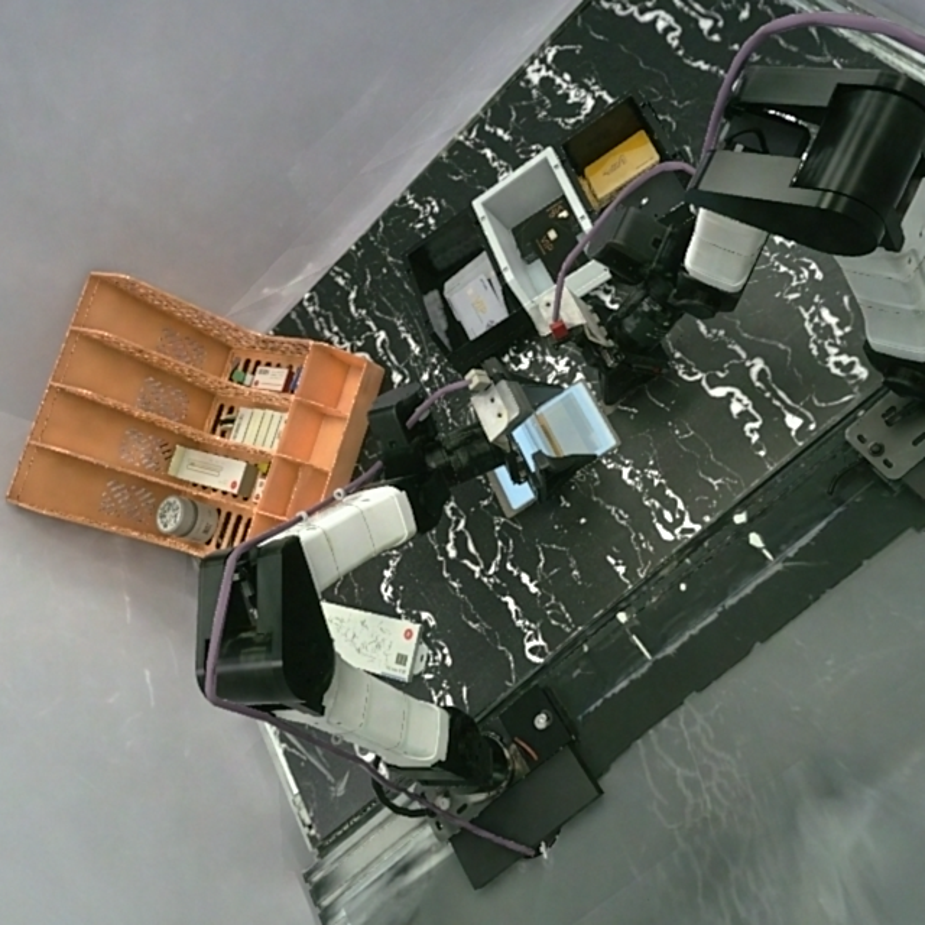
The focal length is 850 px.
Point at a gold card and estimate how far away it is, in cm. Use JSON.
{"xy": [600, 174], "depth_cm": 108.3}
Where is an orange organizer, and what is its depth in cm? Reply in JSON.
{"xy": [90, 447], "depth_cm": 120.7}
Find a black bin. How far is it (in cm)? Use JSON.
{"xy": [610, 120], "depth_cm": 104.3}
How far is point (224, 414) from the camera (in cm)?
135.3
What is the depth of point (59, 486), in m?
1.180
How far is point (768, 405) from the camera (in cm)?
91.3
